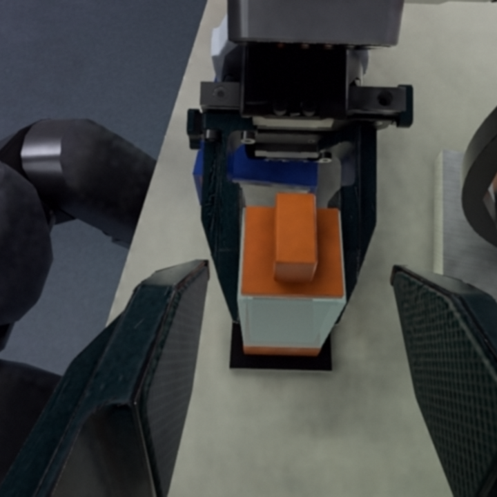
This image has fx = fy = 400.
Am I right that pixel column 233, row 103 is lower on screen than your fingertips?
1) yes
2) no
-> 2
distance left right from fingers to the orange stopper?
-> 3 mm right
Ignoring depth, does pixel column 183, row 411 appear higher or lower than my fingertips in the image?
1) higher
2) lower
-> 2
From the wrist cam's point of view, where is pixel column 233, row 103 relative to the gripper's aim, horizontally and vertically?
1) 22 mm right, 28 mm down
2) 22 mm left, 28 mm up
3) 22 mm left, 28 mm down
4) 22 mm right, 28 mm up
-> 2
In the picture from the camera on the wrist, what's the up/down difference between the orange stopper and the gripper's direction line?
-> 2 mm up
